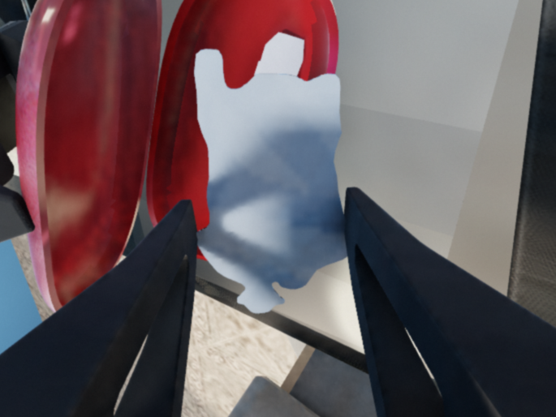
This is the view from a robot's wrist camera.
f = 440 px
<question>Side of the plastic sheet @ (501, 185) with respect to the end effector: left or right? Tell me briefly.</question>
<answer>right</answer>
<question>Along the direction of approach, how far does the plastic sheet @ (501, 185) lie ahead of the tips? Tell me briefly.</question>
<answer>0.039 m forward.</answer>
